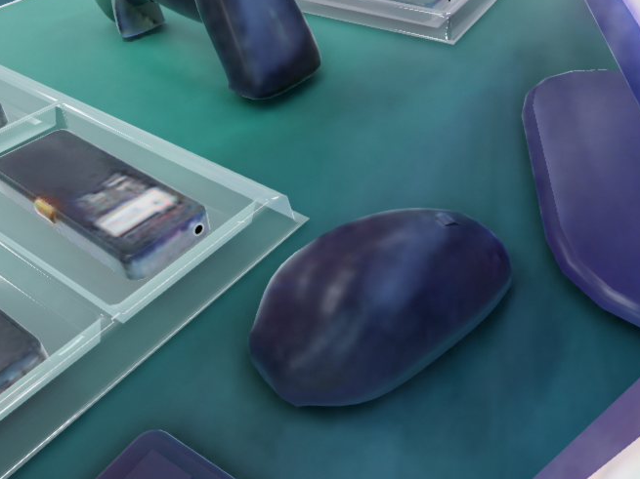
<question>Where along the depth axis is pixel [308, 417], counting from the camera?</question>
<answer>20.9cm</answer>
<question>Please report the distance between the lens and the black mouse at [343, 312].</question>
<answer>20.1cm</answer>
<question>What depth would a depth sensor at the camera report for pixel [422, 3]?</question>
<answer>44.2cm</answer>
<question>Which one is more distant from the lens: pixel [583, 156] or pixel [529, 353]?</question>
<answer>pixel [583, 156]</answer>
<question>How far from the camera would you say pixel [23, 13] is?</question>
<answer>48.9cm</answer>
